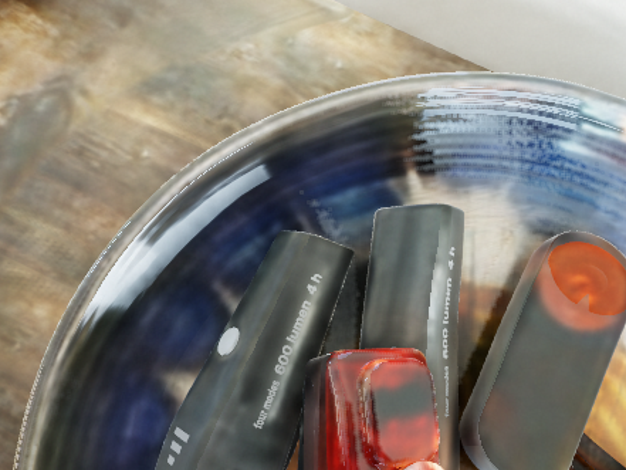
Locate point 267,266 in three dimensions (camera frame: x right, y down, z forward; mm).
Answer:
(-14, 10, 196)

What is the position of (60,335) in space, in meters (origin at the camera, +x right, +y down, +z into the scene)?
(-0.074, 0.030, 0.187)

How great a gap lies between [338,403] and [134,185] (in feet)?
0.454

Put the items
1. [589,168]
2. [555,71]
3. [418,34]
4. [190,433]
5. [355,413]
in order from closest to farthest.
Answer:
[355,413] → [190,433] → [589,168] → [555,71] → [418,34]

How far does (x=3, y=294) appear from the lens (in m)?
0.237

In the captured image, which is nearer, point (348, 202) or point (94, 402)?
point (94, 402)

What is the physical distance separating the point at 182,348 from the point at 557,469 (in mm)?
124

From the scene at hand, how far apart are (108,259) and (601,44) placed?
0.179 metres

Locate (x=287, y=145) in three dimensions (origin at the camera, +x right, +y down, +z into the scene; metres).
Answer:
(-0.008, -0.029, 0.205)

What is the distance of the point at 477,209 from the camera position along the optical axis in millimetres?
222

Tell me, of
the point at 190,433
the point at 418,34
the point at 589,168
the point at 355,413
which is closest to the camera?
the point at 355,413

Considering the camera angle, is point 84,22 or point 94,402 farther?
point 84,22

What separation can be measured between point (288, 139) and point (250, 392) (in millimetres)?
81

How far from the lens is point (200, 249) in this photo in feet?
0.684

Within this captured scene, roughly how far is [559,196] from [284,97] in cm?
11.4

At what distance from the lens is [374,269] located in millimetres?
189

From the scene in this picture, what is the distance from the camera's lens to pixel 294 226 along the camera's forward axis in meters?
0.219

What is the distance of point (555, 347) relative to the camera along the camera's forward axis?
0.611ft

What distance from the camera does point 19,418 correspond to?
22.4 cm

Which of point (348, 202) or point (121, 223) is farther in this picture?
point (121, 223)

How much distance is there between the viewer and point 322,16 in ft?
0.869

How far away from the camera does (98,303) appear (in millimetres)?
192

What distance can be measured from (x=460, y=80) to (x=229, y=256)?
3.80 inches
